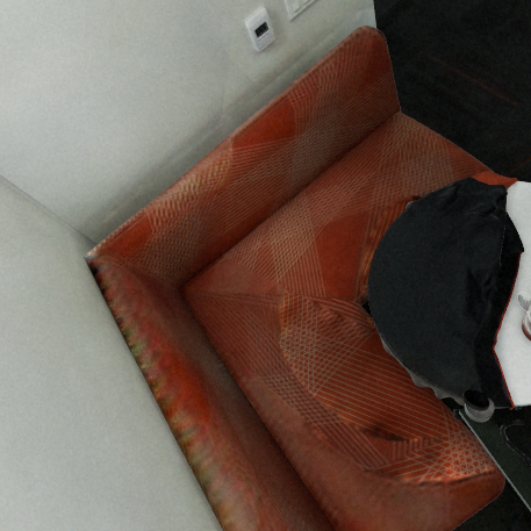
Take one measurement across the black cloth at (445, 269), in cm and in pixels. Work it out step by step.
True size ≈ 58.8 cm
Endpoints: (438, 398), (450, 182)
Size in the image = √((450 - 438)² + (398 - 182)²) = 216 px
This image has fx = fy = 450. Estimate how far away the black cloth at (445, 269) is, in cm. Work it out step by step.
Distance = focal length · true size / size in the image = 450 · 58.8 / 216 = 122.5 cm
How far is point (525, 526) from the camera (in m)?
1.481
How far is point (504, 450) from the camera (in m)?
0.490
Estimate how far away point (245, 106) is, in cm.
178.6
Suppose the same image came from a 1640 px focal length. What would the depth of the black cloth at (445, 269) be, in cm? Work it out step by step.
Distance = focal length · true size / size in the image = 1640 · 58.8 / 216 = 446.4 cm
